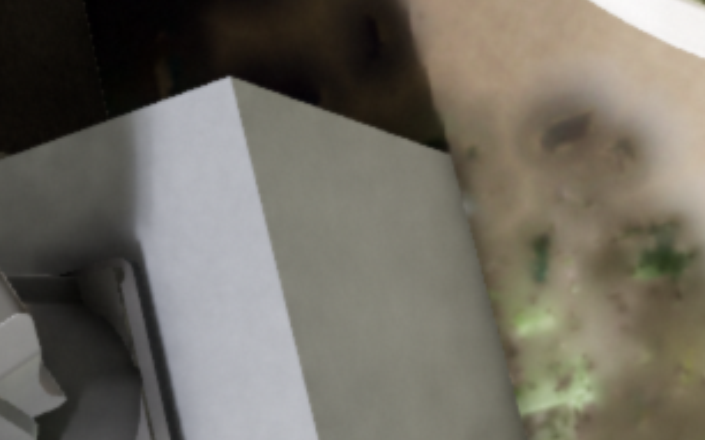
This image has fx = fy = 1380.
What's the range from the camera to the point at (547, 309)? I need it in centimetres. Format: JSON
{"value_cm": 52.4}
For my depth test, please say which of the point at (35, 190) and the point at (685, 109) is the farther object. Format: JSON
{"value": "point at (685, 109)"}
please estimate depth for the point at (254, 58)
I need it in centimetres. Format: JSON
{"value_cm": 57.9}
